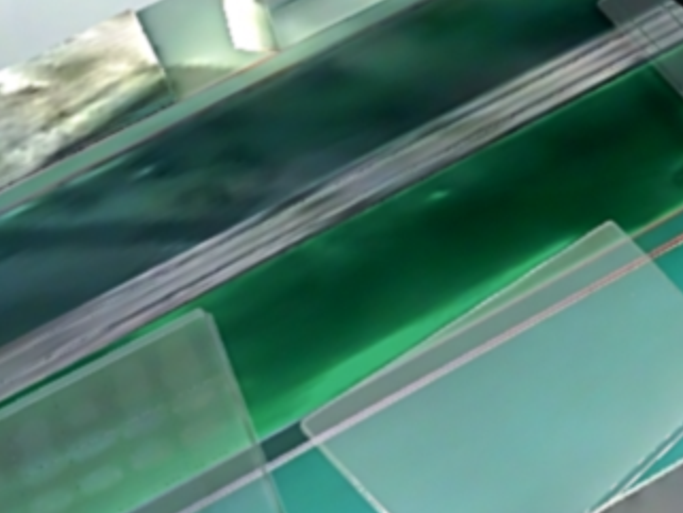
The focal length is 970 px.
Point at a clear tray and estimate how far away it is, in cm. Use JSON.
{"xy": [515, 441], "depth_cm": 115.6}
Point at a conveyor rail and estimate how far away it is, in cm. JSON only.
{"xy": [3, 369], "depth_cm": 133.9}
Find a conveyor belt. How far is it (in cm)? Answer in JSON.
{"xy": [20, 267], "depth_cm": 143.1}
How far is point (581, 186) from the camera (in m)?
1.347
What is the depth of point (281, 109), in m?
1.508
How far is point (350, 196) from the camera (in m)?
1.395
